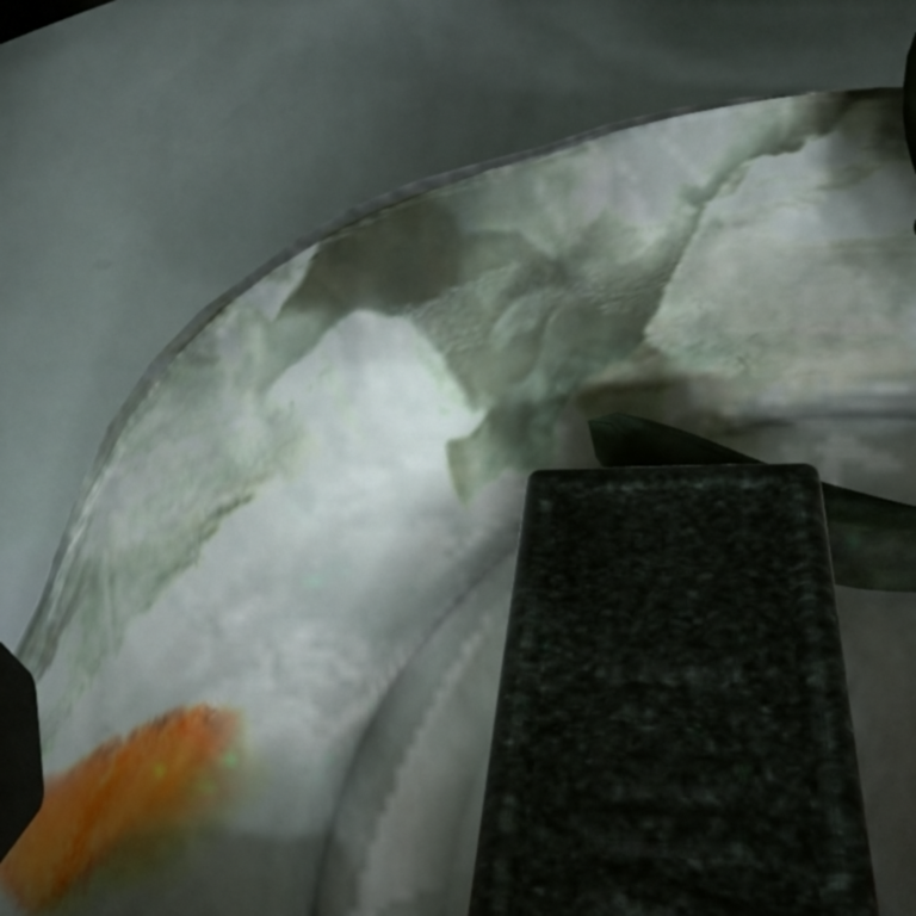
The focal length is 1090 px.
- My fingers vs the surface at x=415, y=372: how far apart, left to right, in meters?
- 0.010 m to the left
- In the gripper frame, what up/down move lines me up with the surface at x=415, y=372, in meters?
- 0.017 m up
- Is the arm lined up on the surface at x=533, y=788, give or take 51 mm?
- yes
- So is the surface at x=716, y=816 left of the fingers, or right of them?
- right
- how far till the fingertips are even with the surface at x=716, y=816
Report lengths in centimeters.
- 3.8 cm
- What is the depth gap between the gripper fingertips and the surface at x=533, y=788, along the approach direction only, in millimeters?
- 46 mm
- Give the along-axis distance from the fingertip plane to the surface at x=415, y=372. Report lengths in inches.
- 4.7 in
